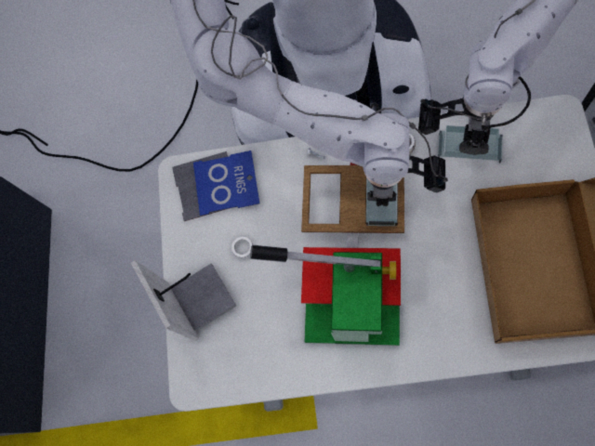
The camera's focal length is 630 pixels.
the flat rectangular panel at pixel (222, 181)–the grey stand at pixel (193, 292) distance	27 cm
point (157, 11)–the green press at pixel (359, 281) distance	175 cm
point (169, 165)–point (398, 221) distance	57 cm
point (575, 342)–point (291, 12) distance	89 cm
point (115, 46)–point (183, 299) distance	146 cm
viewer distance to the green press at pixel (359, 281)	119 cm
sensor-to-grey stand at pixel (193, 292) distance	139 cm
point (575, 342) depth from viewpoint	129 cm
